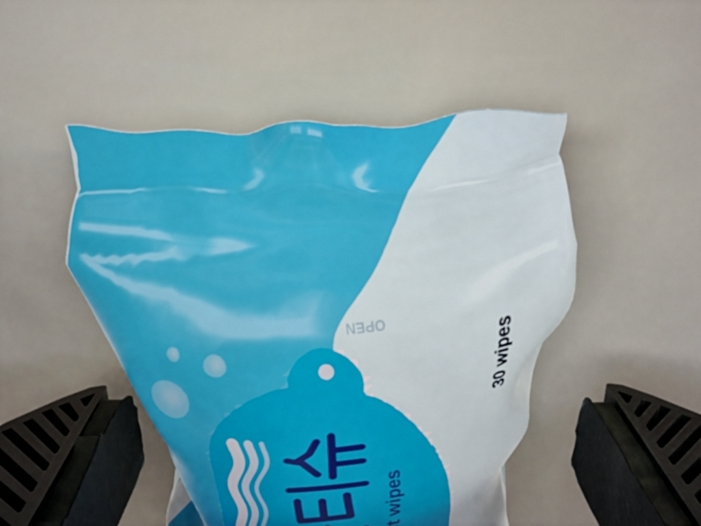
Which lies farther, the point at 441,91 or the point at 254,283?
the point at 441,91

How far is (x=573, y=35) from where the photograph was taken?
0.133m

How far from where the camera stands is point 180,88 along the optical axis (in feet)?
0.456

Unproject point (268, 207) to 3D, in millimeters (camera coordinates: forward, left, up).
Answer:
(111, 13, 9)

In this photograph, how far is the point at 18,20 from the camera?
131mm

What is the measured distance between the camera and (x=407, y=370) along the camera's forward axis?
11.0 cm

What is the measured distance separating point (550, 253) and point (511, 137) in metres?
0.019

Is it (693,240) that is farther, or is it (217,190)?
(693,240)

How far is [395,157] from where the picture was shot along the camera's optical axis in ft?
0.366

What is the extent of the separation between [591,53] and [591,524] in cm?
15.5

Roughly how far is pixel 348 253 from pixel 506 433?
0.046m

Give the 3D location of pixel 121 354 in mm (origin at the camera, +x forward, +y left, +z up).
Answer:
(113, 38, -15)

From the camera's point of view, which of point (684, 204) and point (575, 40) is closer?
point (575, 40)

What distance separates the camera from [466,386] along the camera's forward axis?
113mm

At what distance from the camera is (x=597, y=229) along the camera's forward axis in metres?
0.158

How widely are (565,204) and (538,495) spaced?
133 millimetres

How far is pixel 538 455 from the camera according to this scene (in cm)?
20.3

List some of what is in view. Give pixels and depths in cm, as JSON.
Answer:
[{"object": "wet wipes pack", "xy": [315, 259], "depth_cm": 10.9}]
